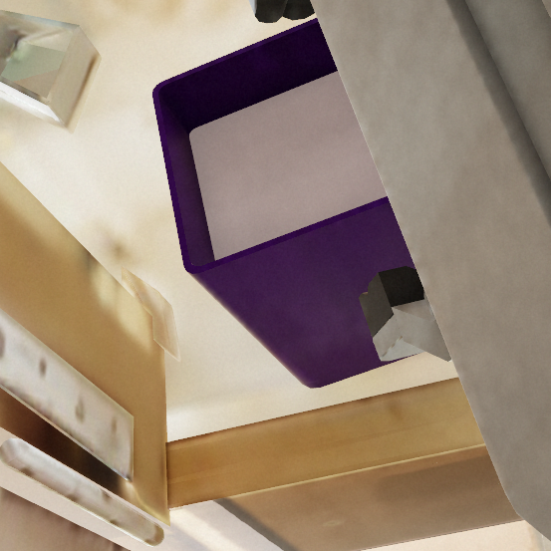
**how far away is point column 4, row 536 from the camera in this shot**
19.2 cm

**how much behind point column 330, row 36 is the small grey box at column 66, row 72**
26.2 cm

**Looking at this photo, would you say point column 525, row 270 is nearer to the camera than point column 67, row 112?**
Yes

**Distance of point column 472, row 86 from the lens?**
11.7 cm

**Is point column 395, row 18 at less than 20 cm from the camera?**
Yes

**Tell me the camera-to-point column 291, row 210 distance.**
26.1 cm

